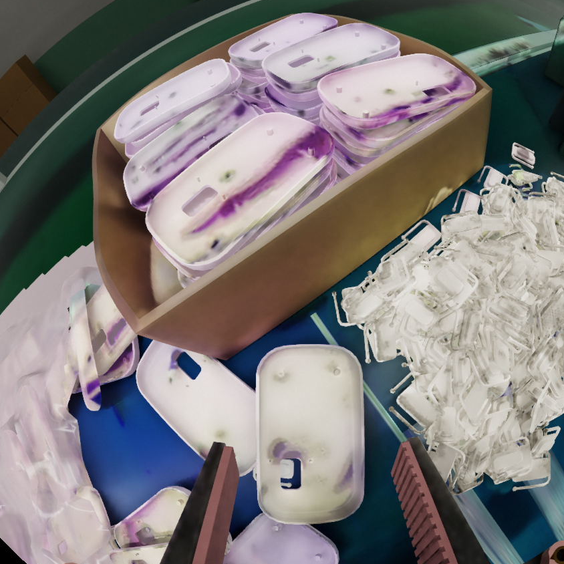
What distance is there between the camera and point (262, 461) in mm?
111

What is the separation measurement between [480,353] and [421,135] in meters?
0.10

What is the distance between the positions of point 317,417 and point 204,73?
22.3 centimetres

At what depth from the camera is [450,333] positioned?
11.7 cm

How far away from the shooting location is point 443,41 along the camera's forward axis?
187mm

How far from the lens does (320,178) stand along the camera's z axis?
0.12m

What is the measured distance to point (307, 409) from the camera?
12.0 cm

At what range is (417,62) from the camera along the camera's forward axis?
119 millimetres

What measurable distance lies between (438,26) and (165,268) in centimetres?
39.7

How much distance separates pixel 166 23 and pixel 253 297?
839 millimetres

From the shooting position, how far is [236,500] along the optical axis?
118mm

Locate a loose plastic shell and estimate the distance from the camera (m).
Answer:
(295,420), 0.119 m

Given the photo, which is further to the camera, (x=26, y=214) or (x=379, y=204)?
(x=26, y=214)

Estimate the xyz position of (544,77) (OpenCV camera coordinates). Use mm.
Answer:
(296, -225, 154)

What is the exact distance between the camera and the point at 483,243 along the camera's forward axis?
0.394 feet

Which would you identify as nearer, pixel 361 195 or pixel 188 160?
pixel 361 195

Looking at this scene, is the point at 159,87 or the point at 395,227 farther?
the point at 159,87

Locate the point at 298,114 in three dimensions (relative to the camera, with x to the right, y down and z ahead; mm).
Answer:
(8, -93, 138)
